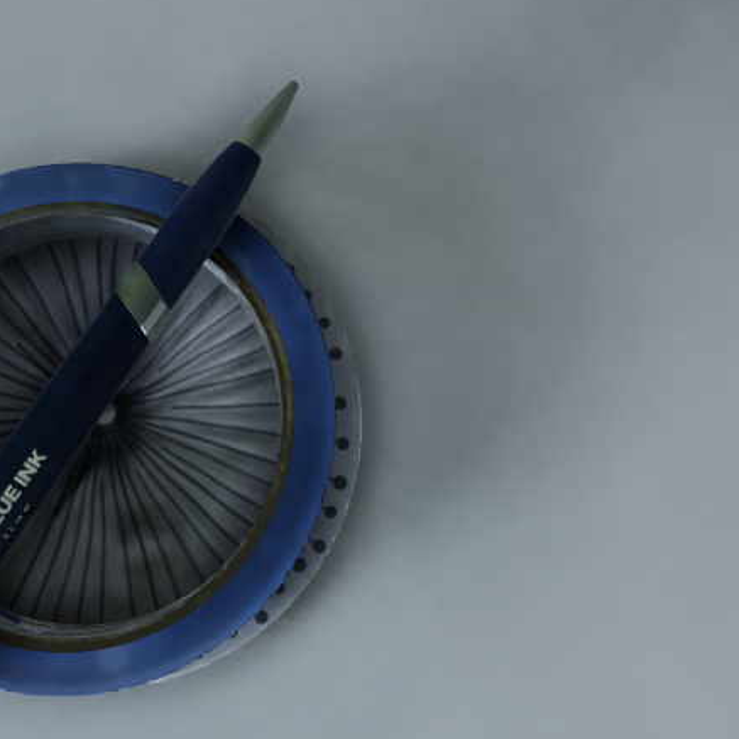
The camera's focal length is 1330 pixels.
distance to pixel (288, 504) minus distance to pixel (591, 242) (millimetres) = -46
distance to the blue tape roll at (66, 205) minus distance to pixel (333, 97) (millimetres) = -42
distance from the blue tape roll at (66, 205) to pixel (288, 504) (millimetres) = 68
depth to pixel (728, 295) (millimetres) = 287
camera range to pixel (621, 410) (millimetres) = 281
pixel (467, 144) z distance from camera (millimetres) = 284
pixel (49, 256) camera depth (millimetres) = 264
